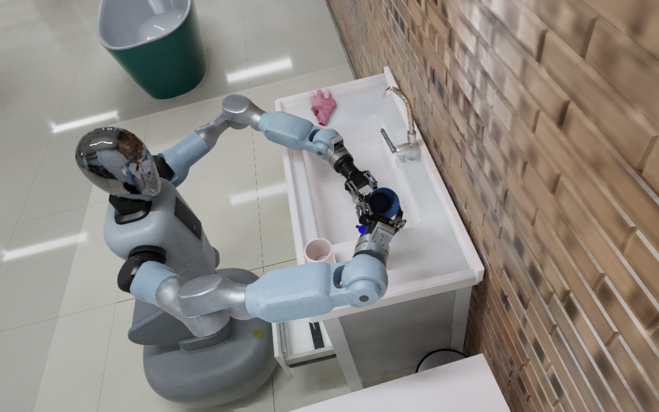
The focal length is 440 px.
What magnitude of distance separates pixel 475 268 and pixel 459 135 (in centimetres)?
35.8

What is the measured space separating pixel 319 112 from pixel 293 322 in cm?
84.0

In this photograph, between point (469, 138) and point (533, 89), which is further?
point (469, 138)

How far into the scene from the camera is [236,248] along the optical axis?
2.436m

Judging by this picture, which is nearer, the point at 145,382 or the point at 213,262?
the point at 213,262

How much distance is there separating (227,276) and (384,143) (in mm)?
909

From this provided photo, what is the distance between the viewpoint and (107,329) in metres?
2.249

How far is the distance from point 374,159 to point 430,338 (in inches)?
28.06

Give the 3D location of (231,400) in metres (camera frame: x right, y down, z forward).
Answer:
(-0.403, 0.799, 1.820)

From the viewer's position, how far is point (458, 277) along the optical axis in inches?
47.62

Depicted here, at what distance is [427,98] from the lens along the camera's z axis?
1.389m

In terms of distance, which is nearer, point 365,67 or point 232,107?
point 232,107

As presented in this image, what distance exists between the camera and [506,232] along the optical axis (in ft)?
3.258

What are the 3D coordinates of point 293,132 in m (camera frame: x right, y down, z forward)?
(-0.121, -0.244, 1.481)

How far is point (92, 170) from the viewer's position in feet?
3.650

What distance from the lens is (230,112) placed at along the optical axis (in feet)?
5.014

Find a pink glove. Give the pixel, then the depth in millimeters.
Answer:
(320, 107), 1803 millimeters

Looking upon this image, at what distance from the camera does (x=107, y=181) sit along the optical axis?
1.138 m
